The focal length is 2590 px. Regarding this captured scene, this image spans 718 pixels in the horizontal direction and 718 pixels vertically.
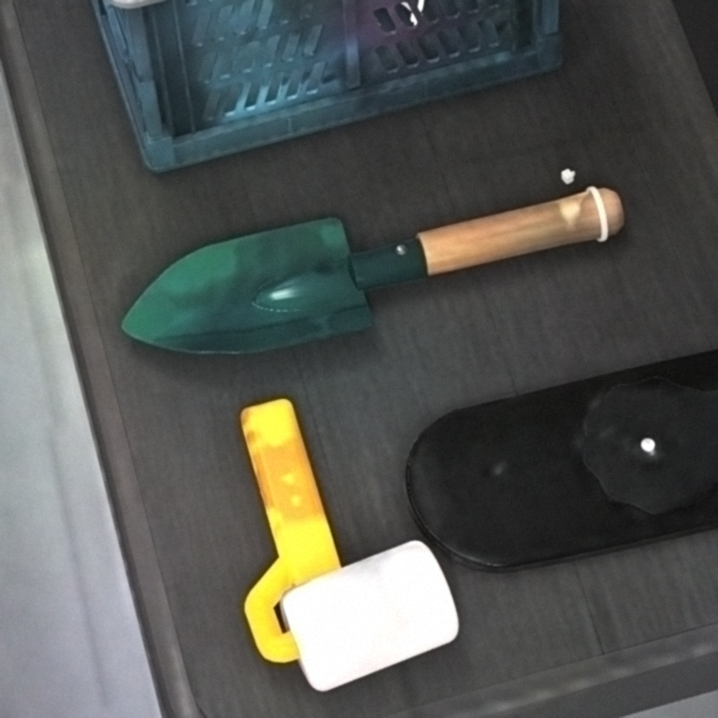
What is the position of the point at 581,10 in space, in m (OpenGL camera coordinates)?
(0.103, 0.160, -1.192)

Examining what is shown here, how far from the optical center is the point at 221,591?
3.412ft

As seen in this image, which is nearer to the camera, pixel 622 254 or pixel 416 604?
pixel 416 604

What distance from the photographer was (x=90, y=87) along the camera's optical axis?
3.870ft

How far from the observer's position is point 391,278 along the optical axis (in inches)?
43.41

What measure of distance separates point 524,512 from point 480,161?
181 millimetres

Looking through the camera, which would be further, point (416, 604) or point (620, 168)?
point (620, 168)

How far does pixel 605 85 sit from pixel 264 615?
0.311 meters

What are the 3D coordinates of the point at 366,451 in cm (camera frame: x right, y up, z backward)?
(0.3, -3.8, -107.2)

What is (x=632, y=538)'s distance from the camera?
1.040m

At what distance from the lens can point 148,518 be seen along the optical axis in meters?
1.059

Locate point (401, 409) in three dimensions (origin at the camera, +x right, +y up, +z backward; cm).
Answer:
(1.8, -2.1, -108.2)

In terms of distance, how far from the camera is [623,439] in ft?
3.482

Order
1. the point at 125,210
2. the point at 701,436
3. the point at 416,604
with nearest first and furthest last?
1. the point at 416,604
2. the point at 701,436
3. the point at 125,210

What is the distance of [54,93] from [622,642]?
37.1 cm

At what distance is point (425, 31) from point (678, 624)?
289 mm

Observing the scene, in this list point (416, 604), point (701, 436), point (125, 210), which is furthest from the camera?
point (125, 210)

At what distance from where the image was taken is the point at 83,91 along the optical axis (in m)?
1.179

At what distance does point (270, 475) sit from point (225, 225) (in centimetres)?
13.7

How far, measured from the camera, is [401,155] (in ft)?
3.780

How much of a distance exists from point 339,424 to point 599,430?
4.25 inches

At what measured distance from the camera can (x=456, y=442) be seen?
1.066 metres

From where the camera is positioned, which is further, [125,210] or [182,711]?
[125,210]
